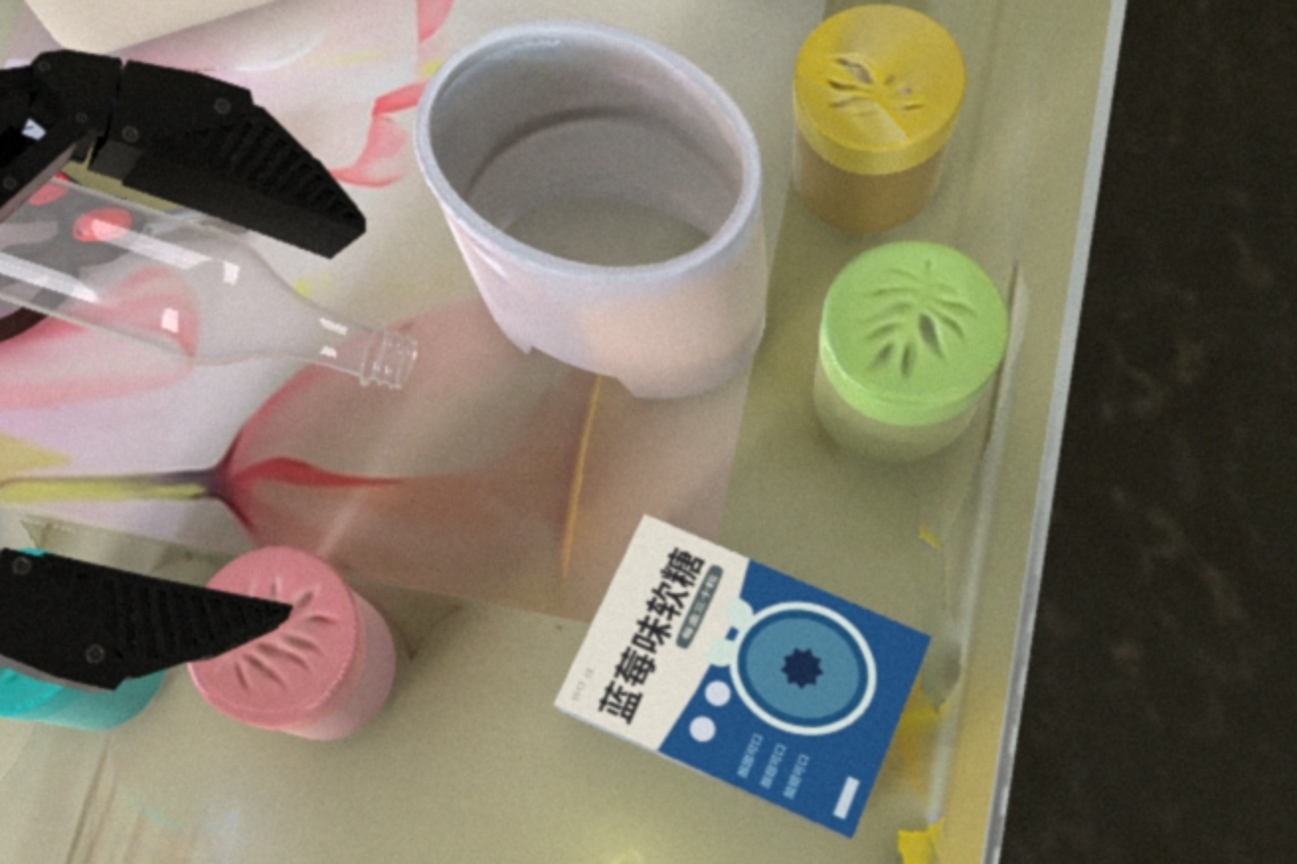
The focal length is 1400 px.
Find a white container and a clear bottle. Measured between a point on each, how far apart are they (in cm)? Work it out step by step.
White container: at (501, 137), depth ≈ 55.3 cm
Clear bottle: at (165, 293), depth ≈ 56.5 cm
Offset across the image ≈ 14.9 cm
Depth offset = 56.5 - 55.3 = 1.2 cm
Distance = √(offset across the image² + depth offset²) = √(14.9² + 1.2²) = 14.9 cm
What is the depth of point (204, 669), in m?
0.495
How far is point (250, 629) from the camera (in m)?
0.361
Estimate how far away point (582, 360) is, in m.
0.554
